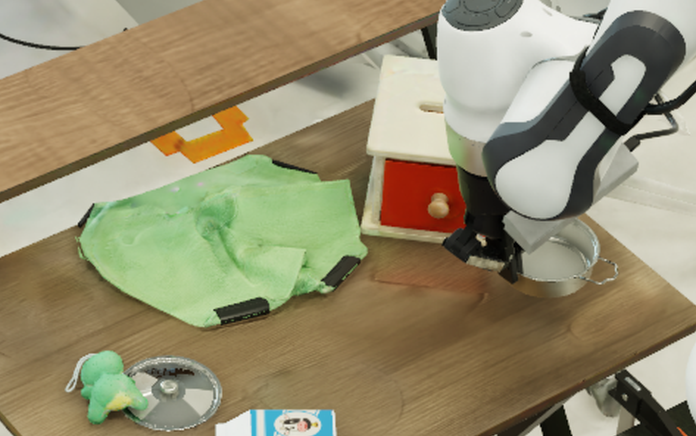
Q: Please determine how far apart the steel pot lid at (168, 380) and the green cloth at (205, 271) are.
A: 15 centimetres
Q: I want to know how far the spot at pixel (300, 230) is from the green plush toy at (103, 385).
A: 31 centimetres
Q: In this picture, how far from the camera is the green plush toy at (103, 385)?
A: 234 centimetres
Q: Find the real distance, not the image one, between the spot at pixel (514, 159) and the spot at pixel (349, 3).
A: 58 centimetres
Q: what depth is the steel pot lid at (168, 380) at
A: 238 centimetres
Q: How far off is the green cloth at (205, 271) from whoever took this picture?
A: 250 centimetres
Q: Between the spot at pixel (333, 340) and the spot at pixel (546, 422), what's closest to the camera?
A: the spot at pixel (333, 340)
